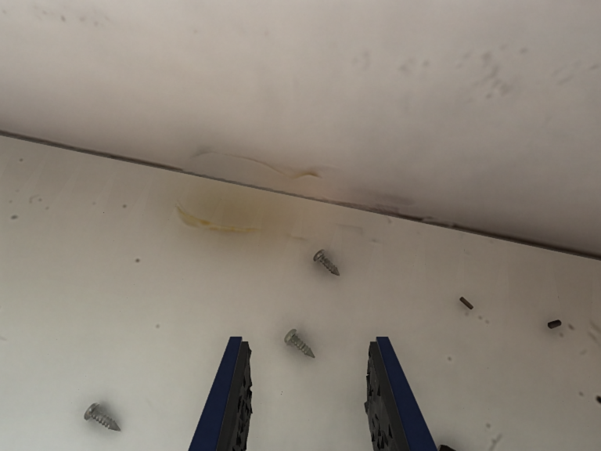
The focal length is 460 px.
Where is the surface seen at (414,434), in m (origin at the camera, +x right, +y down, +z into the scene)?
(0.025, 0.046, 0.101)

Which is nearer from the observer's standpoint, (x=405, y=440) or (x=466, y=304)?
(x=405, y=440)

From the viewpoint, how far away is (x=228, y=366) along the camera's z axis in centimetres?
12.5

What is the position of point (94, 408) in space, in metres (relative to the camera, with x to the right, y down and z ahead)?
(-0.080, 0.071, 0.178)

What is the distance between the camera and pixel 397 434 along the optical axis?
0.102 meters

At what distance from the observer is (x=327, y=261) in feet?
0.684

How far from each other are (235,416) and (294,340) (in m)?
0.083

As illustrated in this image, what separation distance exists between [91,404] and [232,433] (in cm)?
10.2

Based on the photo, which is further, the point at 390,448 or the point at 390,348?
the point at 390,348

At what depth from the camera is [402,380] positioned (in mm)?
119

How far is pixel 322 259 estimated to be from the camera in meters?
0.208

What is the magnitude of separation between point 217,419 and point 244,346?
0.105ft

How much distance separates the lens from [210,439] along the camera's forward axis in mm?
99

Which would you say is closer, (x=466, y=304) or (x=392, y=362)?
(x=392, y=362)

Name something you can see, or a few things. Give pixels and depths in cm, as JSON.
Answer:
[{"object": "grey screw", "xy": [111, 425], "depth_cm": 17.7}, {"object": "small screw", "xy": [293, 338], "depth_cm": 19.1}]

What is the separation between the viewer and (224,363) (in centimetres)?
12.6

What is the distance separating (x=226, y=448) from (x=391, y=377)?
1.82 inches

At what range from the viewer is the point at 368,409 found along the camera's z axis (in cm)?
13.9
